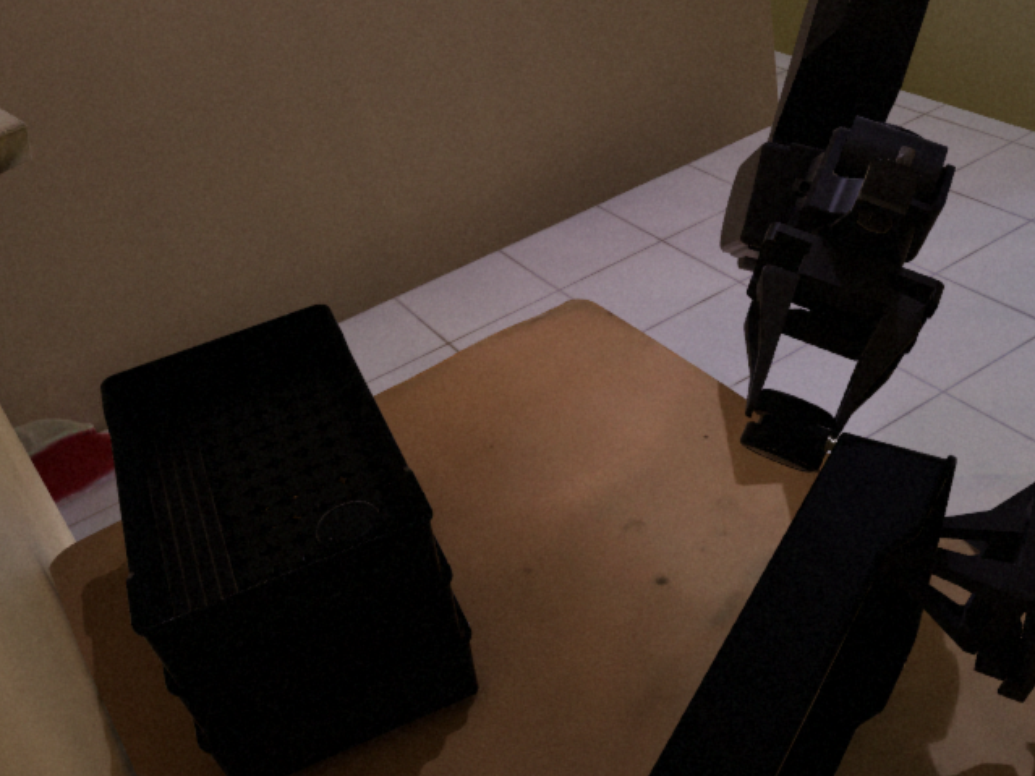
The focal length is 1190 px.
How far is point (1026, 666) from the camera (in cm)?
64.2
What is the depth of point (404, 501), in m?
0.853
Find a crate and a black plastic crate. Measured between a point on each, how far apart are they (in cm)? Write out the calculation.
Crate: at (200, 642), depth ~ 73.2 cm
Black plastic crate: at (857, 635), depth ~ 74.6 cm
Difference in the image plane ~ 40.7 cm
Depth difference = 74.6 - 73.2 = 1.4 cm
Straight-line distance = sqrt(difference in the image plane**2 + depth difference**2) = sqrt(40.7**2 + 1.4**2) = 40.7 cm
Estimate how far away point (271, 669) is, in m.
0.764
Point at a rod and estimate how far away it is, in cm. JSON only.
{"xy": [166, 457], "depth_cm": 93.3}
